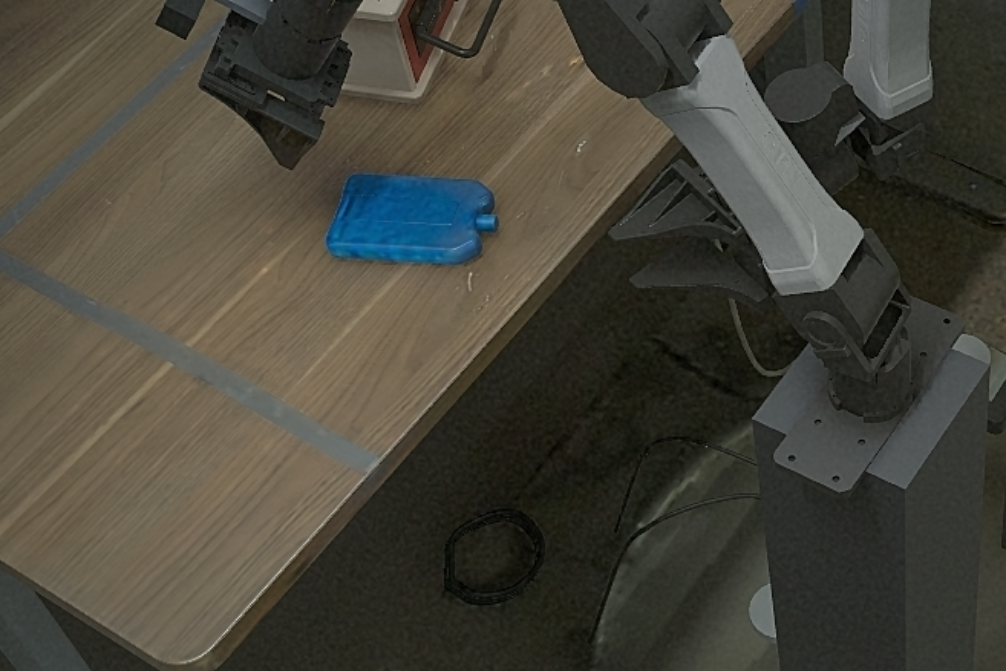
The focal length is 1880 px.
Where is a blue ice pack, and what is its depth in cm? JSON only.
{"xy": [435, 215], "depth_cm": 161.8}
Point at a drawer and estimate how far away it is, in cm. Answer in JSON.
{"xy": [418, 14], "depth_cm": 170.7}
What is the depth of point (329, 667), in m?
2.39
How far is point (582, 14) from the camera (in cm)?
124.3
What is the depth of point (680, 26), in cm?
126.2
